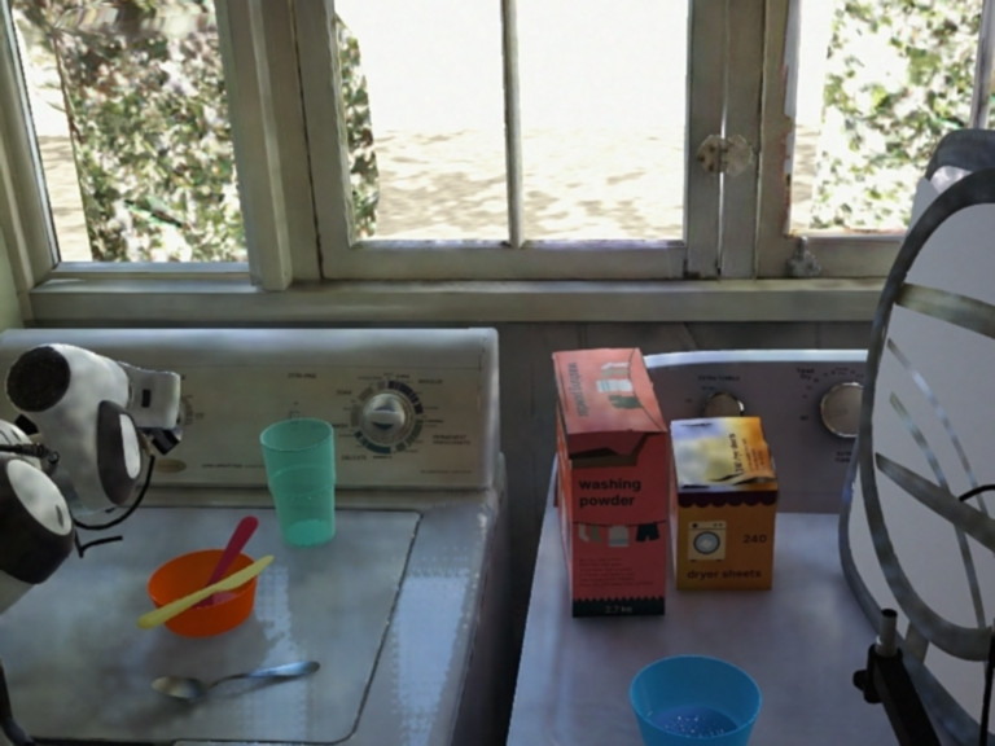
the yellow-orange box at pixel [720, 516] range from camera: 1.4 metres
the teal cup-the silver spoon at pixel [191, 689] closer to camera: the silver spoon
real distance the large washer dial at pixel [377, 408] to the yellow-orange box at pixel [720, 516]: 0.5 metres
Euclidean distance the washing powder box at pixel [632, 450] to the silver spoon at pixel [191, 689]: 0.5 metres
